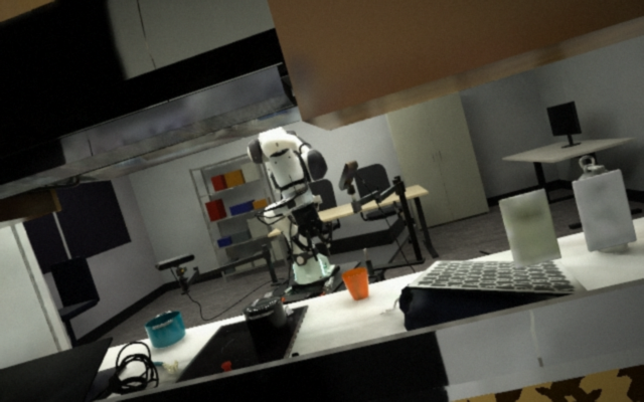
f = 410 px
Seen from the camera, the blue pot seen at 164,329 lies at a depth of one hundred twenty-seven centimetres.
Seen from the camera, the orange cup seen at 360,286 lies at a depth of one hundred nineteen centimetres.
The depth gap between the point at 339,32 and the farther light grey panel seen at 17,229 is ninety-four centimetres.
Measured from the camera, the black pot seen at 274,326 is one hundred ten centimetres away.
